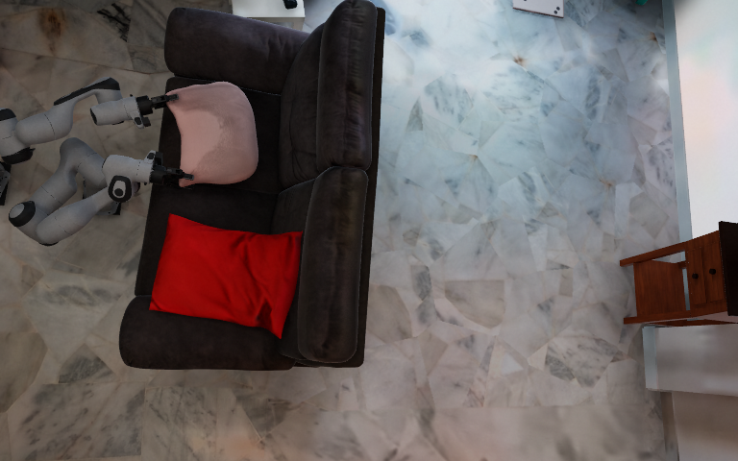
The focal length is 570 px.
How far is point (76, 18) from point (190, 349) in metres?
1.865

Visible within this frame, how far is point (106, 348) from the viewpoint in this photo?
8.557 feet

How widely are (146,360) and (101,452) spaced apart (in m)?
0.726

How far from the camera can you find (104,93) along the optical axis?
2.278m

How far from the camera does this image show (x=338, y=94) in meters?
2.113

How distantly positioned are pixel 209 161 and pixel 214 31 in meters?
0.594

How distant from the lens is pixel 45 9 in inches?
112.36

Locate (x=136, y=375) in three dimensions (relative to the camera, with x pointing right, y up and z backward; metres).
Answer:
(-1.065, -0.664, -2.615)

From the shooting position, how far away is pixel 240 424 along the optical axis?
2.674 meters

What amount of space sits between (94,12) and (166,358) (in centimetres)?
188.5

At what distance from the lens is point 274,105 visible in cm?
255.6

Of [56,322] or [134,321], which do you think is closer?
[134,321]

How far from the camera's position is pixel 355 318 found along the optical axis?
77.29 inches

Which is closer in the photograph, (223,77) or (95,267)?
(223,77)

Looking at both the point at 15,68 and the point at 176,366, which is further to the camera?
the point at 15,68

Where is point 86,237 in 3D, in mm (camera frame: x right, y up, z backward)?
(-1332, -34, -2683)

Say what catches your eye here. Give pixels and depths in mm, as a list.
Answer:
- red pillow (230, 261): 2232 mm
- pink pillow (218, 111): 2271 mm

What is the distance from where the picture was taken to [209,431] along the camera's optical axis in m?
2.637
